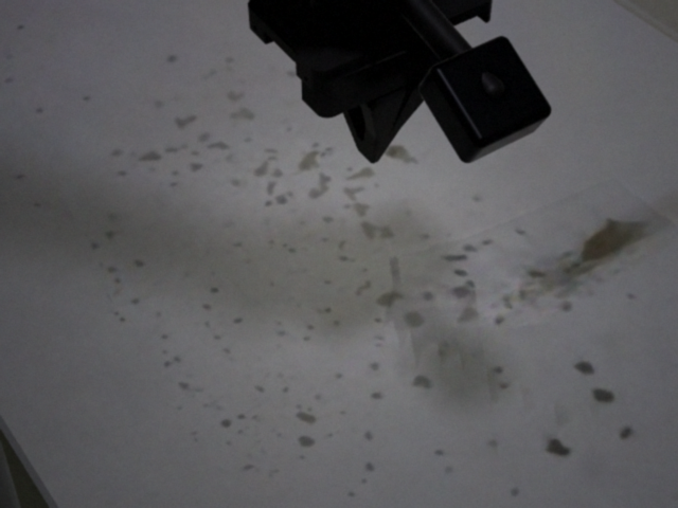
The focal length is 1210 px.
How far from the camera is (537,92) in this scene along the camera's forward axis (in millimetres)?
519

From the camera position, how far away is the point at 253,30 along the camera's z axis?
22.70 inches

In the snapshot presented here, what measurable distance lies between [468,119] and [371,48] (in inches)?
2.85

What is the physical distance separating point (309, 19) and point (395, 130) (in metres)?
0.08

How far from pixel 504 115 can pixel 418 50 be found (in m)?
0.08

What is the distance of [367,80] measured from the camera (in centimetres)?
55.9

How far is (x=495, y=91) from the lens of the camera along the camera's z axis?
0.51 m

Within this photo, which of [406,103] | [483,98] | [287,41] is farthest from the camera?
[406,103]

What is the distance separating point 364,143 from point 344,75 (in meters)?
0.09

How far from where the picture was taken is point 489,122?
508mm

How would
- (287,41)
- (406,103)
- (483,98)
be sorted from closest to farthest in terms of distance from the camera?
(483,98)
(287,41)
(406,103)

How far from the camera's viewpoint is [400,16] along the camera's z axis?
550mm

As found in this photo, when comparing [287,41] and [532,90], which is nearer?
[532,90]

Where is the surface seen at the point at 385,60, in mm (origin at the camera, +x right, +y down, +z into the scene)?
(21, -90, 559)

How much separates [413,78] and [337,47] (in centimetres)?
4.5

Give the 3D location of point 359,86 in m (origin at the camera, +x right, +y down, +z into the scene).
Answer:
(0.010, -0.078, 0.558)

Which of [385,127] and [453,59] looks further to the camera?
[385,127]

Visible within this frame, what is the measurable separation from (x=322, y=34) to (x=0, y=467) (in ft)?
1.46

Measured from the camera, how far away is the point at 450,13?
1.857 feet

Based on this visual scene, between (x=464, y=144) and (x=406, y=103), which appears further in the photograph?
(x=406, y=103)

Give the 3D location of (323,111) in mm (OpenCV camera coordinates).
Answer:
(-7, -65, 555)

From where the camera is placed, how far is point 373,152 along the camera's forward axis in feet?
2.07

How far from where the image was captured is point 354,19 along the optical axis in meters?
0.55
